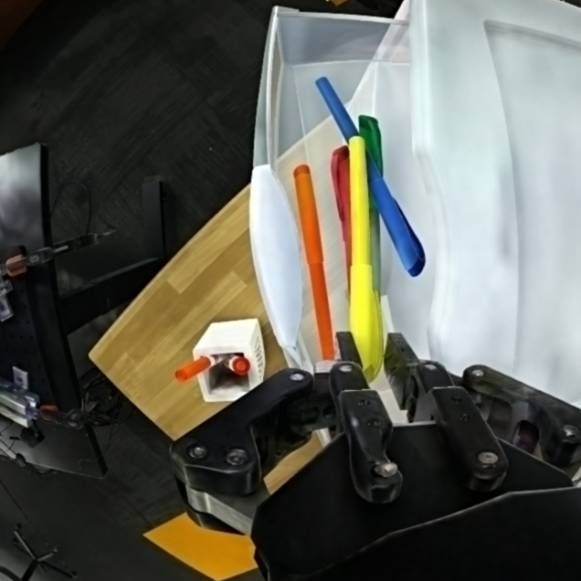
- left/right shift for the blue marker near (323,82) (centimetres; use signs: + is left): 1.9
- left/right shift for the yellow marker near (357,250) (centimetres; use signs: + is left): 0.4
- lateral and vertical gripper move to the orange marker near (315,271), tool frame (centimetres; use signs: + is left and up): 2.4, 2.8
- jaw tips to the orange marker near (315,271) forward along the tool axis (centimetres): 5.1
